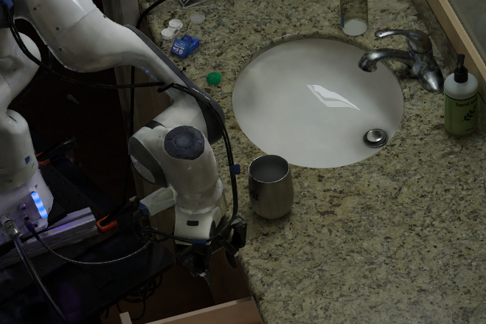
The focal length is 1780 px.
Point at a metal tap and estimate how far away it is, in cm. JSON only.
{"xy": [424, 73], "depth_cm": 367.0}
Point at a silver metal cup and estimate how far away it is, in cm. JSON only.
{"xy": [266, 172], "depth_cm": 347.5}
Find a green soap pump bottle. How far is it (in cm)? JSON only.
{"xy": [454, 105], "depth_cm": 349.7}
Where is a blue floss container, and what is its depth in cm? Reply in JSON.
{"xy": [178, 48], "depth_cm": 383.1}
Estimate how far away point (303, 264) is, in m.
3.383
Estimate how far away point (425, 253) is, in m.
3.359
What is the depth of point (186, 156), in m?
2.982
